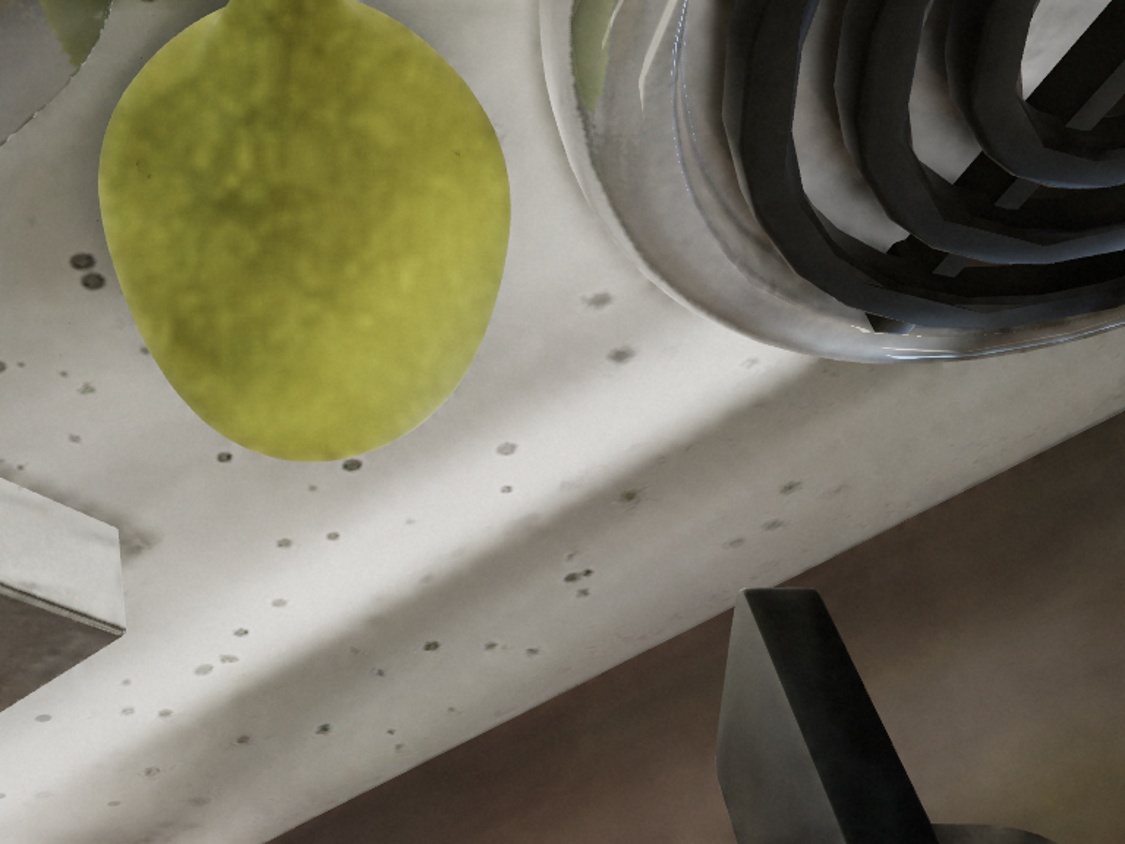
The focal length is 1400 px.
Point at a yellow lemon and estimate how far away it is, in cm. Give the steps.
Position in the image: (311, 267)
Edges: (104, 230), (509, 230)
Size in pixels = 509 - 104 = 405 px
Physical size ~ 3.7 cm
Distance = focal length * physical size / size in pixels = 1400 * 3.7 / 405 = 12.8 cm
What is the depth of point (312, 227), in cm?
11.7
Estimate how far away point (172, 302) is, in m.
0.124
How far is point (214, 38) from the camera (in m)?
0.117
